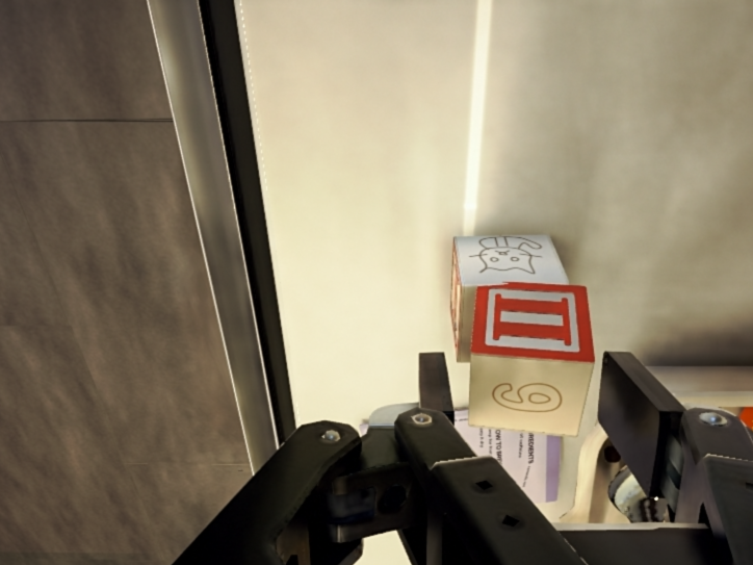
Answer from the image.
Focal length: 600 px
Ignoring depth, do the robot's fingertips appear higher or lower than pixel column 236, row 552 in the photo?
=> higher
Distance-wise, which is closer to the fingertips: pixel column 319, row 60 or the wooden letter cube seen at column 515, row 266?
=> the wooden letter cube seen at column 515, row 266
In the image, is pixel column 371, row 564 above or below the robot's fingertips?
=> below
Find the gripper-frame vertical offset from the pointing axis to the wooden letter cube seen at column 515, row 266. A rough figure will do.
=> up by 3 cm
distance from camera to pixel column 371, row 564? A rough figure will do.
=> 30 cm
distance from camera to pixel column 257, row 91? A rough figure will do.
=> 17 cm
